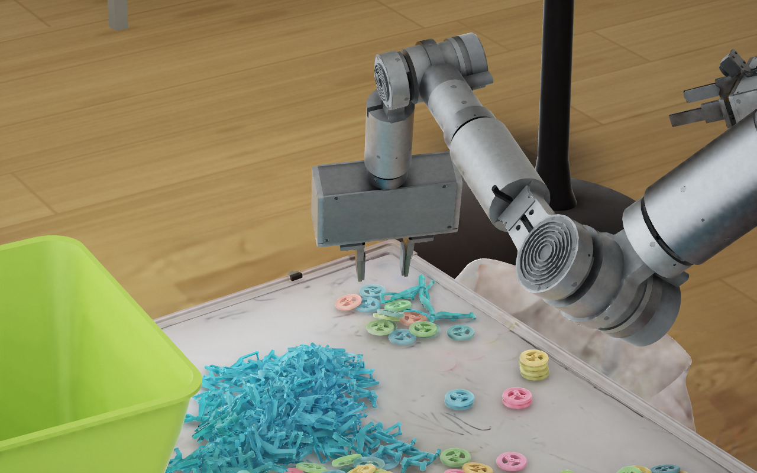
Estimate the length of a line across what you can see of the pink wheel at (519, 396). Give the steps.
Real span ≈ 3.0 cm
Opposite edges: (502, 396), (532, 396)
Span in the image = 532 − 502 = 30 px
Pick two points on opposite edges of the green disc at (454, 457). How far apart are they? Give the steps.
Real span ≈ 3.0 cm
Opposite edges: (440, 457), (470, 457)
Span in the image = 470 − 440 = 30 px
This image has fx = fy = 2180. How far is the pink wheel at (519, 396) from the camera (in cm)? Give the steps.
Distance from the camera = focal length × real span ÷ span in the image = 2180 × 3.0 ÷ 30 = 218.0 cm
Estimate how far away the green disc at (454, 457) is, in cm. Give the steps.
Distance from the camera = focal length × real span ÷ span in the image = 2180 × 3.0 ÷ 30 = 218.0 cm
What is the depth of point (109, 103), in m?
4.149
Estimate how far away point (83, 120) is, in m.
4.075
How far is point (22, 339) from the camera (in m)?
2.143
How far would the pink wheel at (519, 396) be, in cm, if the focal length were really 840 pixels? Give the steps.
Distance from the camera = focal length × real span ÷ span in the image = 840 × 3.0 ÷ 30 = 84.0 cm
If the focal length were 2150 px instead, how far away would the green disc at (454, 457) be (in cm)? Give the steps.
Distance from the camera = focal length × real span ÷ span in the image = 2150 × 3.0 ÷ 30 = 215.0 cm
